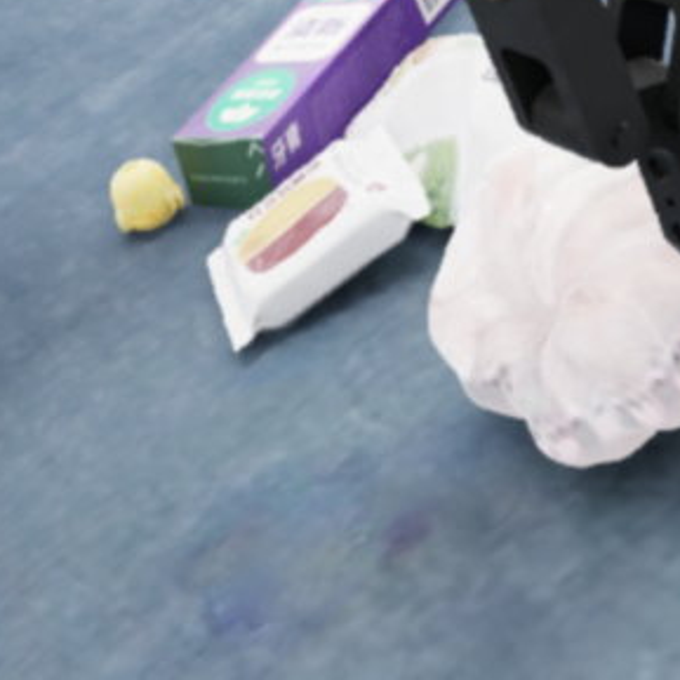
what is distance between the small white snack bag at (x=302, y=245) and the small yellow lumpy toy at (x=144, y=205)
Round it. Around 13 centimetres, point to point.
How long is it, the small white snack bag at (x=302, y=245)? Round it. Probably 10 centimetres.
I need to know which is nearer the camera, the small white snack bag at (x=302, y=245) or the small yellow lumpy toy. I'd say the small white snack bag.
